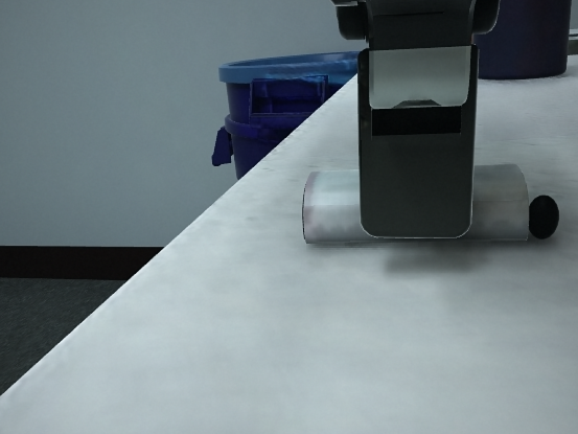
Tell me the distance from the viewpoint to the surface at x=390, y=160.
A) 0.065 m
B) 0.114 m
B)
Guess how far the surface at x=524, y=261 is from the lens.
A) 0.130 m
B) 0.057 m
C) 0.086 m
A)
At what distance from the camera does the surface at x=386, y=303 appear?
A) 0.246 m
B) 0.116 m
B)
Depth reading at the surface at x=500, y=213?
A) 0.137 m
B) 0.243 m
A)
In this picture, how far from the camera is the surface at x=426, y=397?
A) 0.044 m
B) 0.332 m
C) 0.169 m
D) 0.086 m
D)
